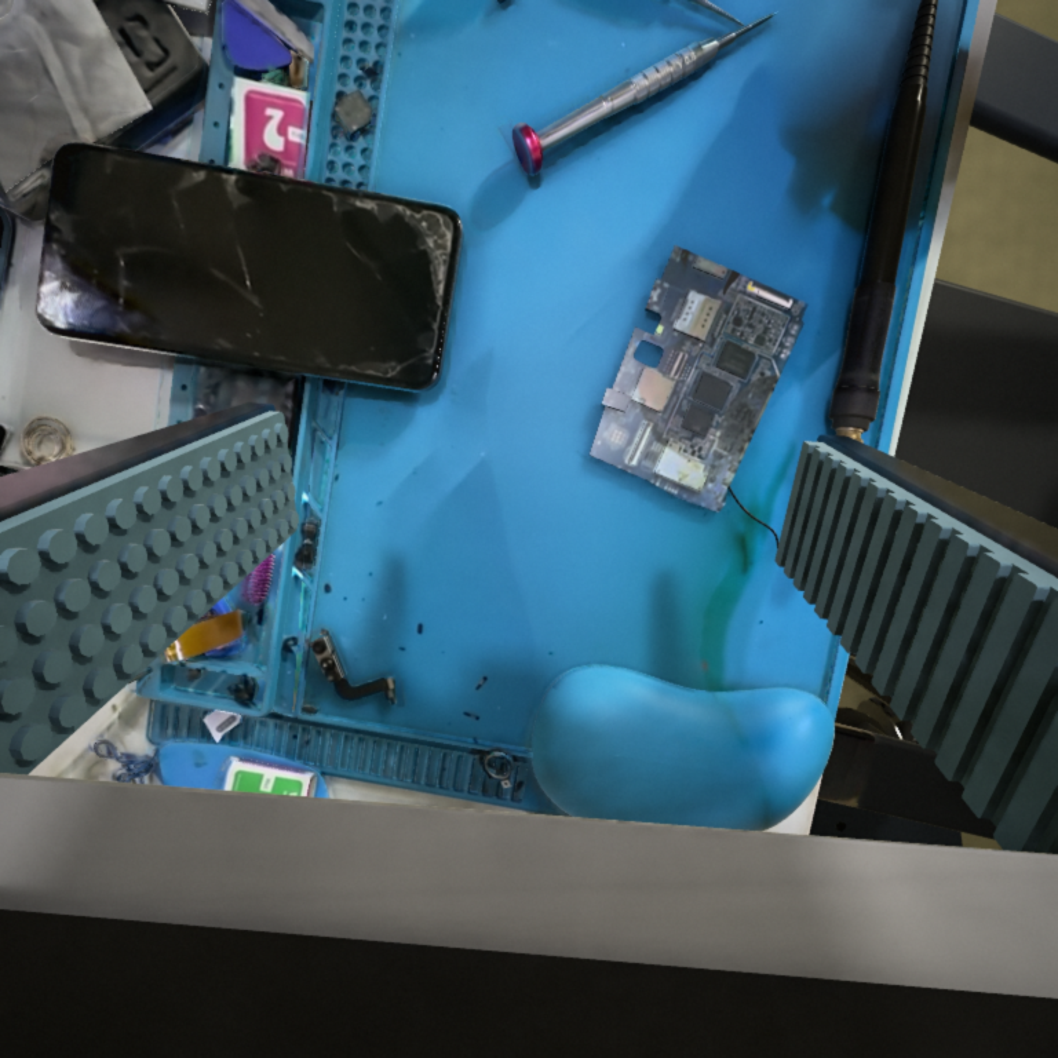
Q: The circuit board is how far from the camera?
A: 23.7 centimetres
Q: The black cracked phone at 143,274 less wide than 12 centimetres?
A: yes
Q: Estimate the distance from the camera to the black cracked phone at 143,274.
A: 22.4 centimetres
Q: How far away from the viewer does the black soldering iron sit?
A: 22.0 centimetres
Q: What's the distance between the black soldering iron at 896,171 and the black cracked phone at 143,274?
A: 29.9 centimetres
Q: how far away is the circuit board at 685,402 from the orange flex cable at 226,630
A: 22.1 centimetres
